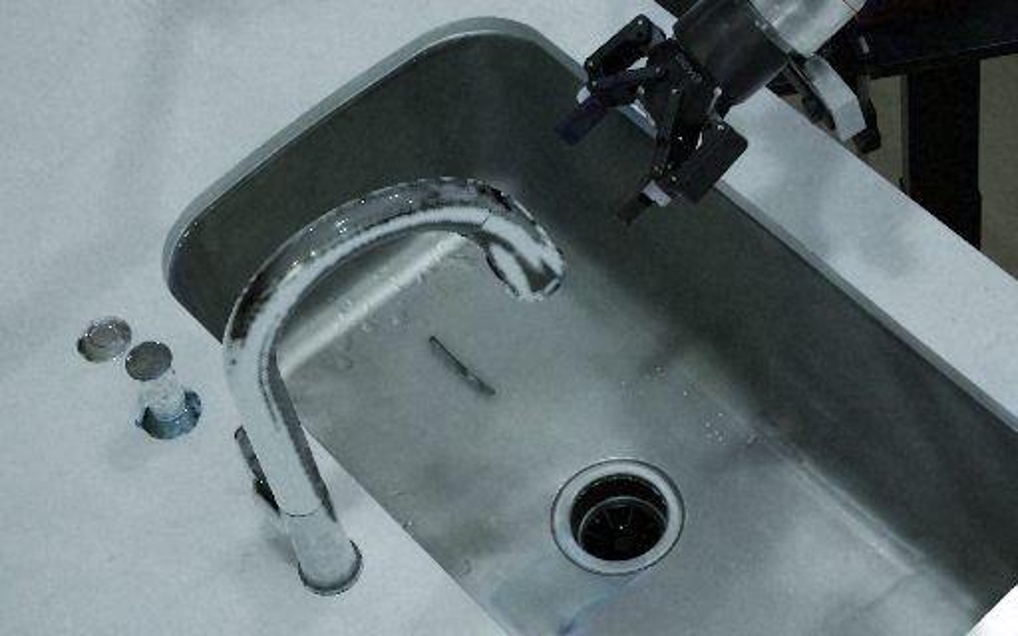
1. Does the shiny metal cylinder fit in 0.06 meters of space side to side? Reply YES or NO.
YES
